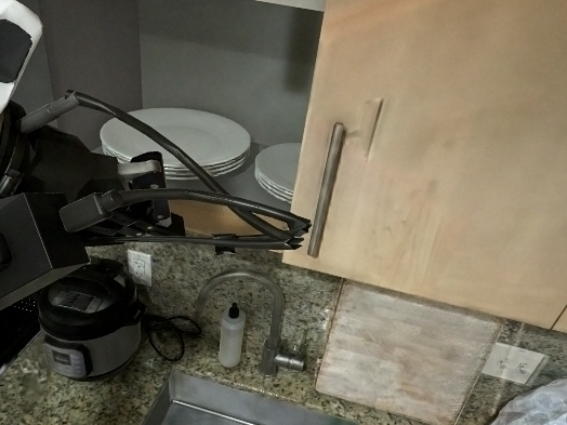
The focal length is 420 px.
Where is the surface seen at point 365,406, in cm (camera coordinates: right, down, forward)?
(22.0, 52.3, 113.6)

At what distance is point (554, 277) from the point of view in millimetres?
580

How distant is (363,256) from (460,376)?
0.613 metres

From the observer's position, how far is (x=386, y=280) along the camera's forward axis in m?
0.643

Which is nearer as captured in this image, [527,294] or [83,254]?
[83,254]

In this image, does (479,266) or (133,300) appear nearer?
(479,266)

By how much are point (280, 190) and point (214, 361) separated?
711 millimetres

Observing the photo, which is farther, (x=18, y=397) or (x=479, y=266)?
(x=18, y=397)

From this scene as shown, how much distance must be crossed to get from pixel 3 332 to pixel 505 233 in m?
1.203

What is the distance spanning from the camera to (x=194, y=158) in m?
0.720

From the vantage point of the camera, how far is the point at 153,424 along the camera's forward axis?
43.63 inches

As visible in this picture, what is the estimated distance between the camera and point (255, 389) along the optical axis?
113.1 cm

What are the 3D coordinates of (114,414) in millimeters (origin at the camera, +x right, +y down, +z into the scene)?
(-415, 495, 1017)

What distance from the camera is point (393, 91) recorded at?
502 millimetres

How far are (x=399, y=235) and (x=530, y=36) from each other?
28.3 cm

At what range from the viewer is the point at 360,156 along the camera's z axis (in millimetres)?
552

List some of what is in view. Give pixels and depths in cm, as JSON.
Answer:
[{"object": "faucet spout", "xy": [199, 304], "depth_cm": 102.4}, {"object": "cookware", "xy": [97, 292], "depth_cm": 101.3}, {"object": "steel faucet", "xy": [271, 360], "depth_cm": 113.4}, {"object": "white soap bottle", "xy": [228, 359], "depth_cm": 115.5}]

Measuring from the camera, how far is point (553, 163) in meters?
0.505
